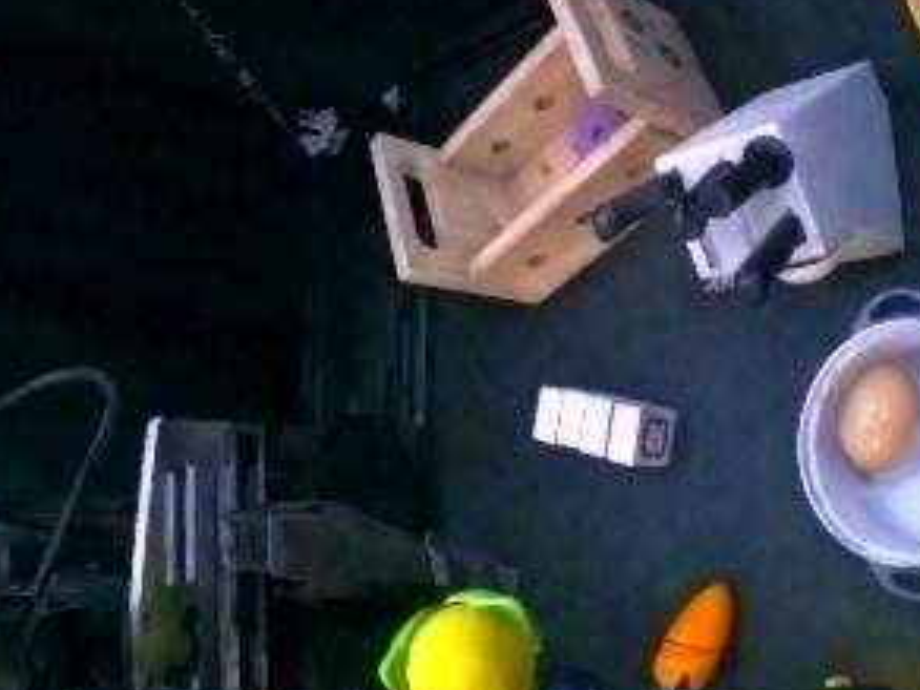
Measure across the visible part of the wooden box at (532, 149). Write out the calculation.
True size ≈ 24.9 cm
Edge pixels: (414, 283), (658, 8)
Size in the image = √((658 - 414)² + (283 - 8)²) = 368 px
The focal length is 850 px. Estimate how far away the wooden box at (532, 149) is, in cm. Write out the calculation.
Distance = focal length × true size / size in the image = 850 × 24.9 / 368 = 57.5 cm
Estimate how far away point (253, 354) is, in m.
0.868
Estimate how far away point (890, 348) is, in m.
0.407
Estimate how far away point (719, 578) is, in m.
0.501
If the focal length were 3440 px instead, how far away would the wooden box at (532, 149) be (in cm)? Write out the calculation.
Distance = focal length × true size / size in the image = 3440 × 24.9 / 368 = 232.8 cm
